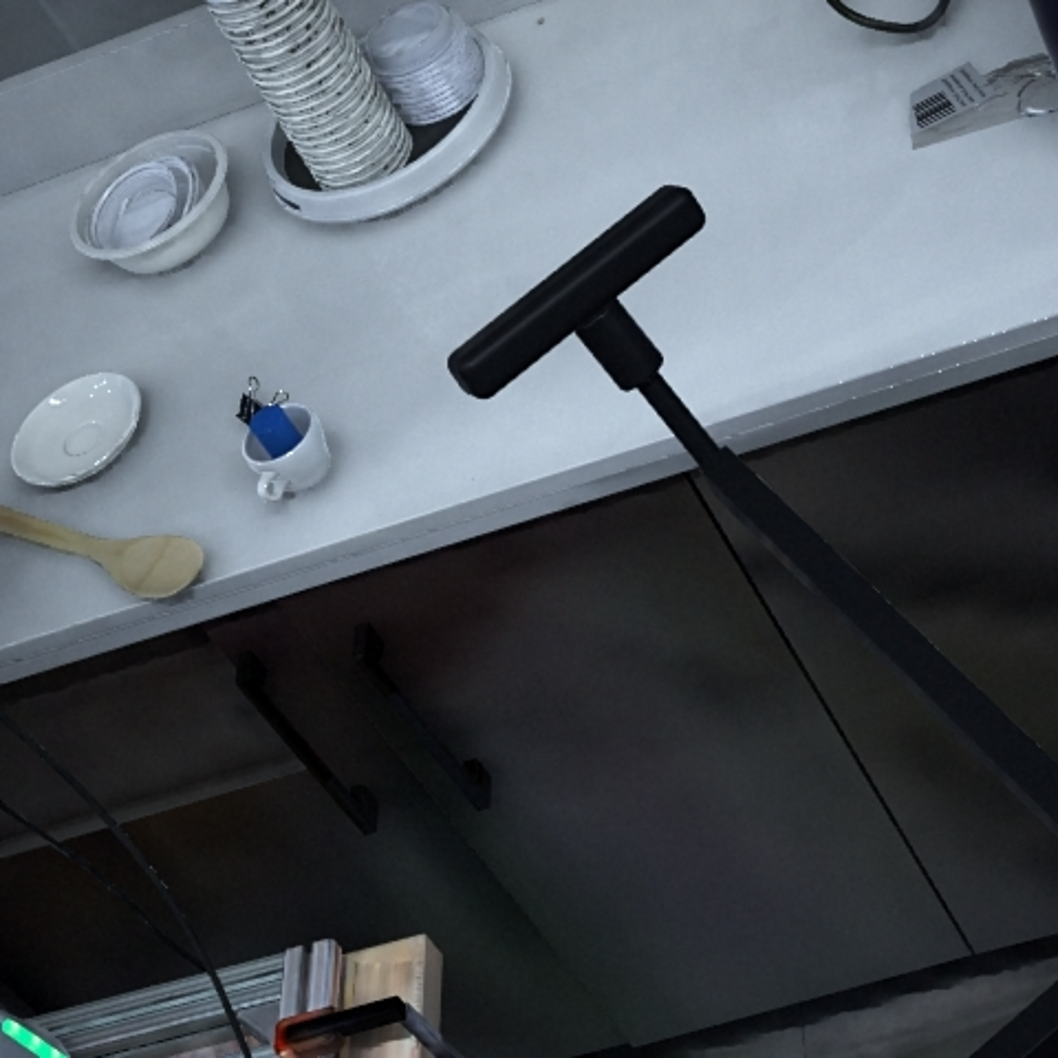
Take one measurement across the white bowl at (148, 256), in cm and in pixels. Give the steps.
Physical size ≈ 14.7 cm
Opposite edges: (102, 259), (220, 142)
Size in pixels = √((220 - 102)² + (259 - 142)²) = 166 px
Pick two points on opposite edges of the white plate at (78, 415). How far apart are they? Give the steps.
Physical size ≈ 12.0 cm
Opposite edges: (26, 481), (129, 378)
Size in pixels = √((129 - 26)² + (481 - 378)²) = 146 px
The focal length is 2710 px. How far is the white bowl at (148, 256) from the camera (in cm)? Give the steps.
Depth = focal length · physical size / size in pixels = 2710 · 14.7 / 166 = 240.0 cm
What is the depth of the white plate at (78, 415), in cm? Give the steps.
Depth = focal length · physical size / size in pixels = 2710 · 12.0 / 146 = 222.7 cm
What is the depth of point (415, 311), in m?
2.187
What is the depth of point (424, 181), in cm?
226.7
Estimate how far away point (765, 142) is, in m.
2.153
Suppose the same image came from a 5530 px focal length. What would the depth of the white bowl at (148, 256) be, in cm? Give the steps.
Depth = focal length · physical size / size in pixels = 5530 · 14.7 / 166 = 489.7 cm
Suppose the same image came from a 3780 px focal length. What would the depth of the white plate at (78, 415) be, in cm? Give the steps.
Depth = focal length · physical size / size in pixels = 3780 · 12.0 / 146 = 310.7 cm
